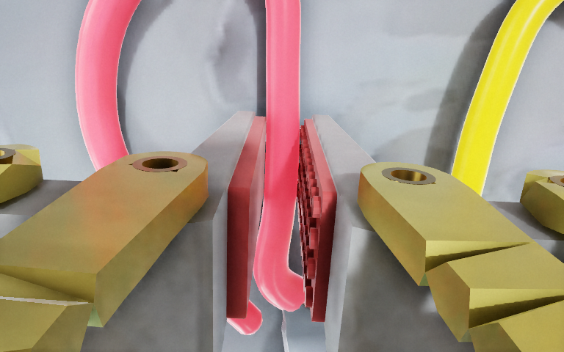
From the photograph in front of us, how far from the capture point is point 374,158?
124mm

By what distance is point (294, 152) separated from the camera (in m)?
0.10

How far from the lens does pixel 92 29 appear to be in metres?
0.09

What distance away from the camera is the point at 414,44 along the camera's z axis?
0.373 feet

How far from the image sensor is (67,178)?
0.13m

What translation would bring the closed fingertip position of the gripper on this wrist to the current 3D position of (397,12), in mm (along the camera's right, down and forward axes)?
(31, -39, 1)

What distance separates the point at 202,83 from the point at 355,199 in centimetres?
7.9

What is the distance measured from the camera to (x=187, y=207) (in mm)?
41

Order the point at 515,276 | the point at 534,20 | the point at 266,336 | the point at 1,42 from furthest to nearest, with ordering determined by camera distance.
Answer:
the point at 266,336 > the point at 1,42 > the point at 534,20 > the point at 515,276

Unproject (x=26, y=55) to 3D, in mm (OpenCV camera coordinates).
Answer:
(-72, -34, 115)

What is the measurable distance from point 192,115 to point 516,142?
0.316 feet

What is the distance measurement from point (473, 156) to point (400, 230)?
7.8 cm

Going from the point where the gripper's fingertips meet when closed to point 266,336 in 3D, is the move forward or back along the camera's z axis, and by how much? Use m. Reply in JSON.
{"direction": "forward", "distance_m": 0.036}

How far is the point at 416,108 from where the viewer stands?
0.392 feet

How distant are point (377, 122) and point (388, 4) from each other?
0.105 ft

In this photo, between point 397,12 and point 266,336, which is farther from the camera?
point 266,336

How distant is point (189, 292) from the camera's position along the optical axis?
46mm

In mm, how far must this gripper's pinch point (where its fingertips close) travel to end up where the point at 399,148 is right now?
38

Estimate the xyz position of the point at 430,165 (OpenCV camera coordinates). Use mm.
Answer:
(45, -3, 125)

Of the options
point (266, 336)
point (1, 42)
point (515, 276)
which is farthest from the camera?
point (266, 336)

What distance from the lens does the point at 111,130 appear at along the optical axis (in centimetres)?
10.5

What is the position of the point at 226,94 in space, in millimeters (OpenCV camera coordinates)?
(-16, -24, 119)

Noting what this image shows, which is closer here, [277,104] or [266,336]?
[277,104]

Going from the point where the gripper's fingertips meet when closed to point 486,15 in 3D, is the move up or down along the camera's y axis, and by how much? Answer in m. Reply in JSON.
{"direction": "up", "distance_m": 0.039}

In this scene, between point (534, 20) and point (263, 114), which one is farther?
point (263, 114)

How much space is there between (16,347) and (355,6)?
111 millimetres

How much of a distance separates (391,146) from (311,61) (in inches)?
1.36
